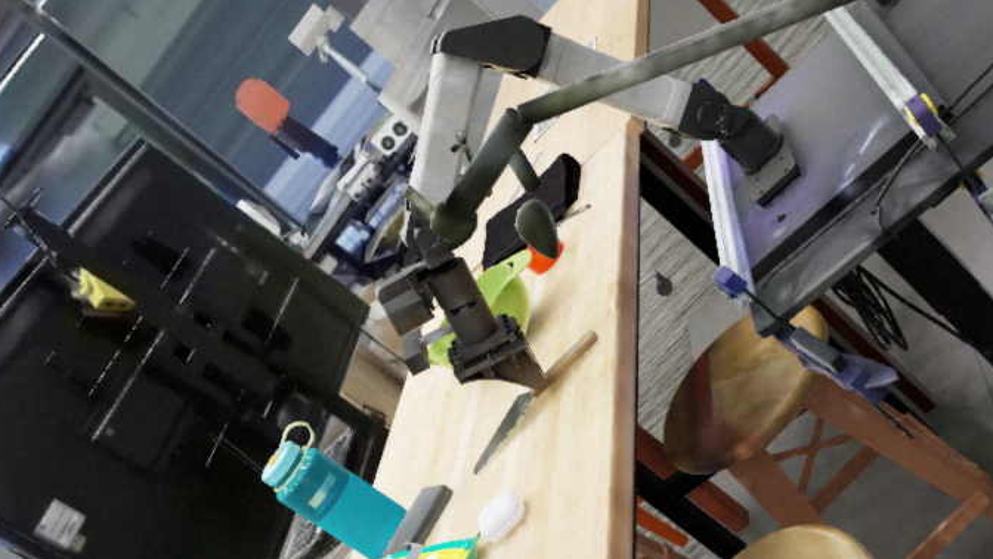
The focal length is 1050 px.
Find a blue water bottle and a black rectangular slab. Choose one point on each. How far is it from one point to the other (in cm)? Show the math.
Blue water bottle: pixel (370, 515), depth ≈ 150.8 cm
Black rectangular slab: pixel (415, 521), depth ≈ 146.9 cm
Offset across the image ≈ 7.0 cm
Depth offset = 150.8 - 146.9 = 3.9 cm
Total distance = √(offset across the image² + depth offset²) = √(7.0² + 3.9²) = 8.0 cm
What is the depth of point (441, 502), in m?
1.462
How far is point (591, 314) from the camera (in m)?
1.473
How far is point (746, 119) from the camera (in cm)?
133.2
